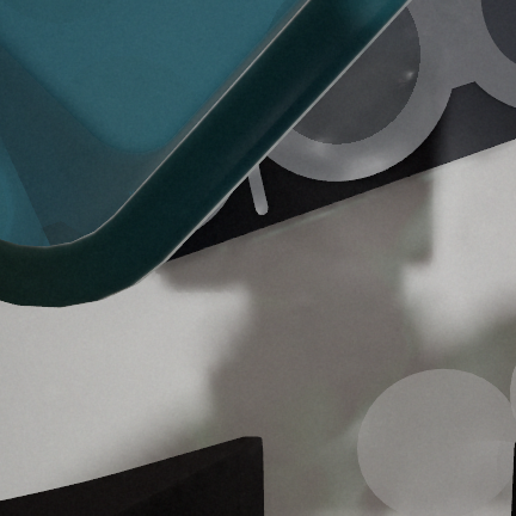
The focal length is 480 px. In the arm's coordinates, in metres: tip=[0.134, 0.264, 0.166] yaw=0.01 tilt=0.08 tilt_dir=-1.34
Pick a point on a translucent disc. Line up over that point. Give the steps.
Translucent disc: pixel (393, 440)
Going straight down, the gripper lands at: (345, 285)
Gap right in the picture ≈ 0.018 m
Gap up in the picture ≈ -0.059 m
Picture right, in the arm's axes = (cos(yaw), sin(yaw)) = (cos(0.01), sin(0.01)) = (1.000, 0.010)
Picture up, in the arm's axes = (-sin(yaw), cos(yaw)) = (-0.010, 1.000)
Move = gap right × picture right + gap up × picture up = 0.018 × (1.000, 0.010) + (-0.059) × (-0.010, 1.000) = (0.019, -0.059) m
New position = tip + move = (0.134, 0.264) + (0.019, -0.059) = (0.153, 0.205) m
Distance to move = √(0.019² + (-0.059)²) = 0.062 m
Lined up before the move (within 0.02 m)? 0.062 ≥ 0.02, so no
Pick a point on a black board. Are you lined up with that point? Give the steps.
Black board: pixel (467, 112)
Going straight down, the gripper lands at: (345, 285)
Gap right in the picture ≈ 0.040 m
Gap up in the picture ≈ 0.060 m
Picture right, in the arm's axes = (cos(yaw), sin(yaw)) = (cos(0.01), sin(0.01)) = (1.000, 0.010)
Picture up, in the arm's axes = (-sin(yaw), cos(yaw)) = (-0.010, 1.000)
Move = gap right × picture right + gap up × picture up = 0.040 × (1.000, 0.010) + 0.060 × (-0.010, 1.000) = (0.039, 0.060) m
New position = tip + move = (0.134, 0.264) + (0.039, 0.060) = (0.173, 0.324) m
Distance to move = √(0.039² + 0.060²) = 0.072 m
Lined up (within 0.02 m)? 0.072 ≥ 0.02, so no
